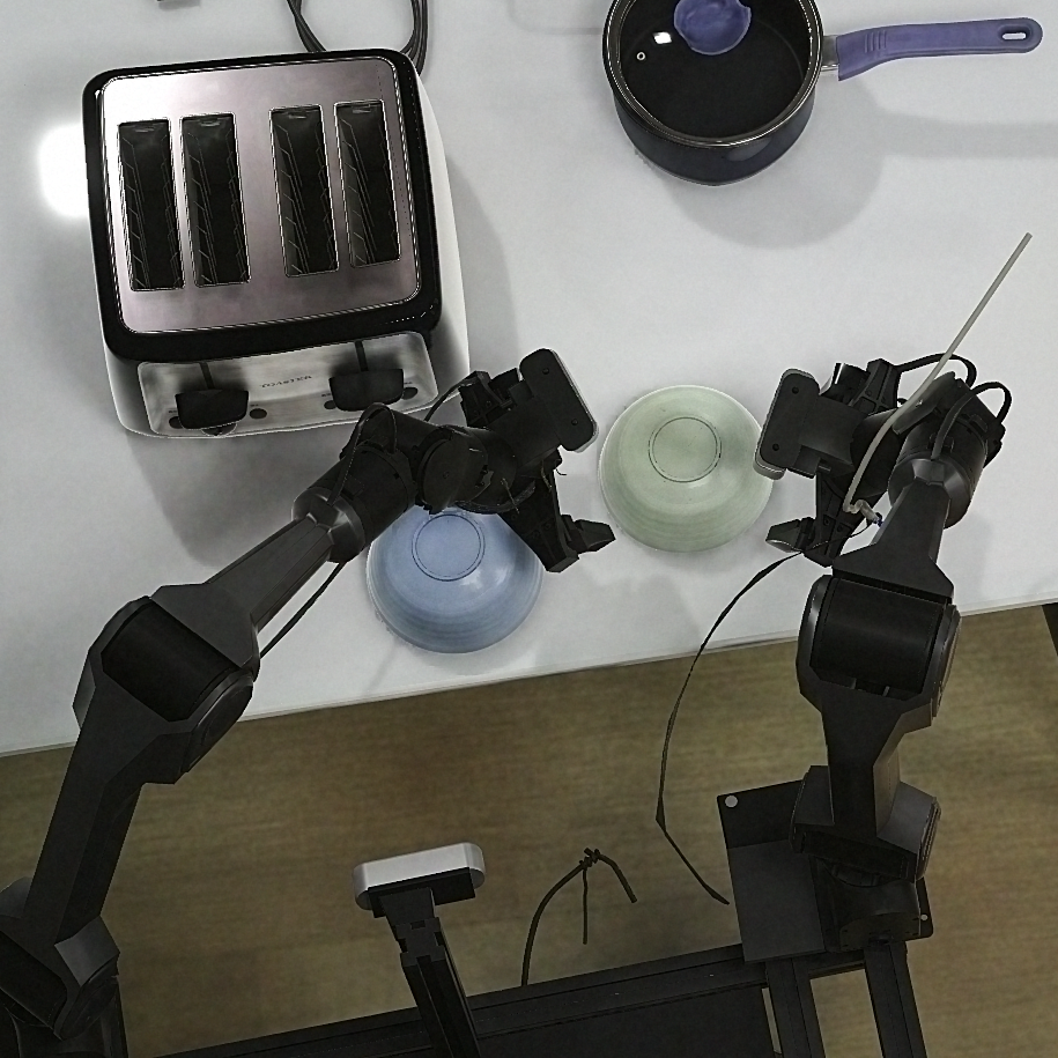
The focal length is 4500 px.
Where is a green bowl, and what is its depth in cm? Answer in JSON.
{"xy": [678, 482], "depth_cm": 330.8}
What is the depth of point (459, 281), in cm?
337.6
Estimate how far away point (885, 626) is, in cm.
287.6
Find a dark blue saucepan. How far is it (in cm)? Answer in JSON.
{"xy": [853, 45], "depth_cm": 339.3}
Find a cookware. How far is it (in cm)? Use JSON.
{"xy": [683, 47], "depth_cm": 337.2}
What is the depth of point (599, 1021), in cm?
329.2
